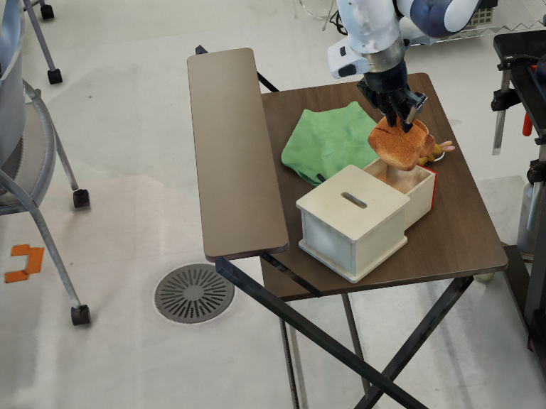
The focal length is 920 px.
viewer distance to the spot at (89, 204) = 9.7 feet
camera range to the wooden drawer box at (365, 236) = 5.3 feet
further back: the spot at (136, 321) or the orange brown toy at (386, 138) = the spot at (136, 321)
depth of the spot at (483, 72) = 10.9 feet
farther from camera (the spot at (484, 65) vs the spot at (119, 290)) = the spot at (484, 65)
